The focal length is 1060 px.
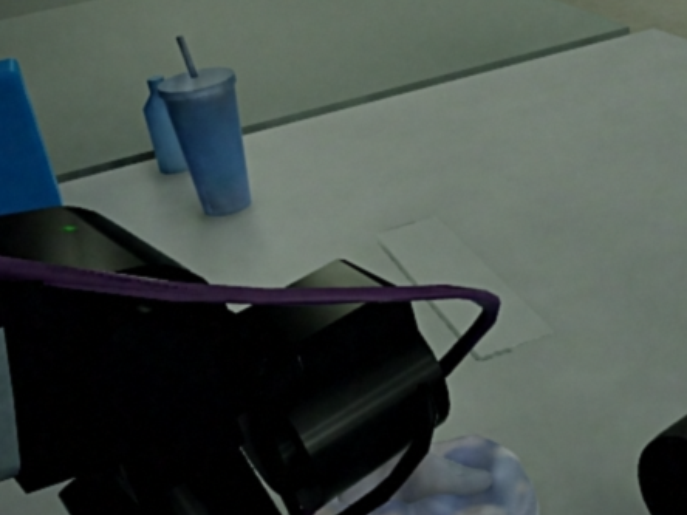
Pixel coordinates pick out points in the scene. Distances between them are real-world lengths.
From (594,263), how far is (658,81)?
0.54 metres

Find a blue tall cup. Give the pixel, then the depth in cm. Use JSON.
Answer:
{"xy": [205, 105], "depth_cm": 122.3}

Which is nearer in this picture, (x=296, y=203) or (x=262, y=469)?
(x=262, y=469)

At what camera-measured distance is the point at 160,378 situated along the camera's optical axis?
296mm

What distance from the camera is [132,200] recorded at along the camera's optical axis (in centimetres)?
139.6

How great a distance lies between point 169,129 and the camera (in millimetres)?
1428

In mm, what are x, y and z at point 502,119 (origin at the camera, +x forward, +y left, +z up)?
(1426, -217, 188)

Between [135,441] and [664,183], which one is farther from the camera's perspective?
[664,183]

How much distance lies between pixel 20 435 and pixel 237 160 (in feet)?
3.29

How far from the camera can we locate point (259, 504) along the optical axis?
346 millimetres

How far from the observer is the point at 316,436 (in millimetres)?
353

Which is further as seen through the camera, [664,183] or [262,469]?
[664,183]

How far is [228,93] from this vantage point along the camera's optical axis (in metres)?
1.24

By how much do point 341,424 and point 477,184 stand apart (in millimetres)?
914

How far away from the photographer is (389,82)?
1.64 m

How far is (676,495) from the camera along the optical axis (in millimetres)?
574

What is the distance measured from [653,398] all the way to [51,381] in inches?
24.56

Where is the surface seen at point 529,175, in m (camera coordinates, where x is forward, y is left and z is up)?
(1.242, -0.222, 0.098)
